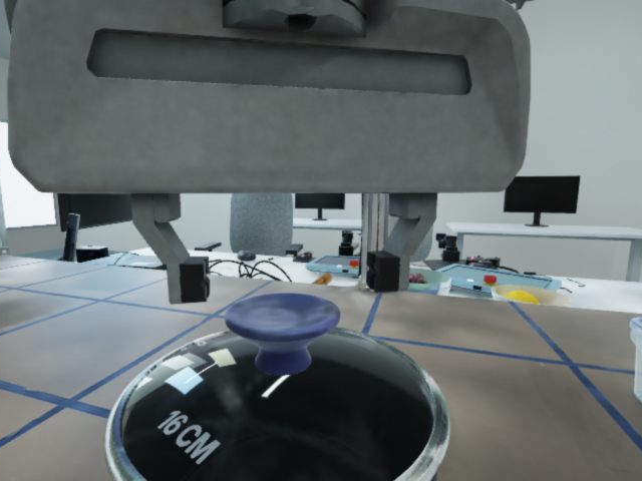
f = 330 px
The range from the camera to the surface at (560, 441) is 27.5 cm.
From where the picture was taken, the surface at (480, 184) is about 14.5 cm away.
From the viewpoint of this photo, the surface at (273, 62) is 12.2 cm away.
